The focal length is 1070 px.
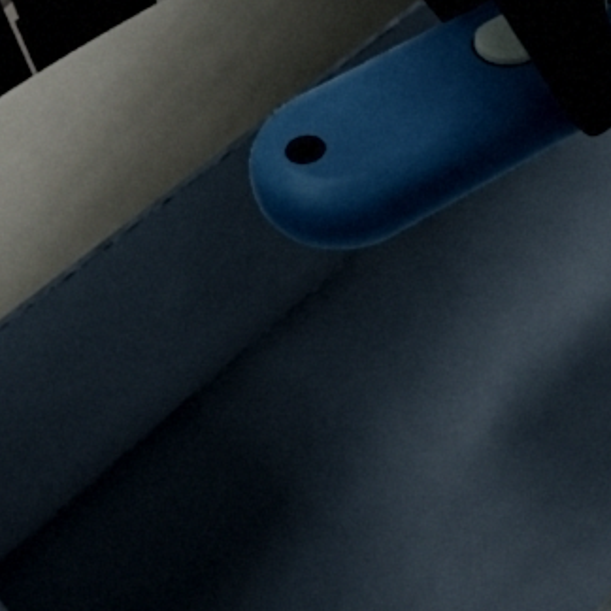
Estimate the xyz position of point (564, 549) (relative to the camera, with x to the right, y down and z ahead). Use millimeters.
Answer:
(51, 48, 215)

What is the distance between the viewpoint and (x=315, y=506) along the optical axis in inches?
9.16

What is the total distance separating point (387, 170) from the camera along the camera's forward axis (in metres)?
0.162

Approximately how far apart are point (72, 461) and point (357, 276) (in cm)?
8.4

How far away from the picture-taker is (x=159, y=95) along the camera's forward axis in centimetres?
34.3

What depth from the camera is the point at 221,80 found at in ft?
1.124

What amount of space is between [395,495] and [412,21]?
0.359ft

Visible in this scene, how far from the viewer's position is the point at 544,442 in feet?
0.759

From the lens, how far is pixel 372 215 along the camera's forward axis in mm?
162

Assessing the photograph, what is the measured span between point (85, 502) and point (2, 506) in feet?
0.066

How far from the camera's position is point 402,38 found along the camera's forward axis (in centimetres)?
25.2

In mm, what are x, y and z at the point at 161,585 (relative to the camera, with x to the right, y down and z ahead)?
(-30, 58, 228)

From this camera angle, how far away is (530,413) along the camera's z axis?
0.776 ft

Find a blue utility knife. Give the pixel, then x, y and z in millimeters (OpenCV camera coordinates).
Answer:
[334, 140], at (5, -26, 167)

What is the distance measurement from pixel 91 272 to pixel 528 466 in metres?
0.100
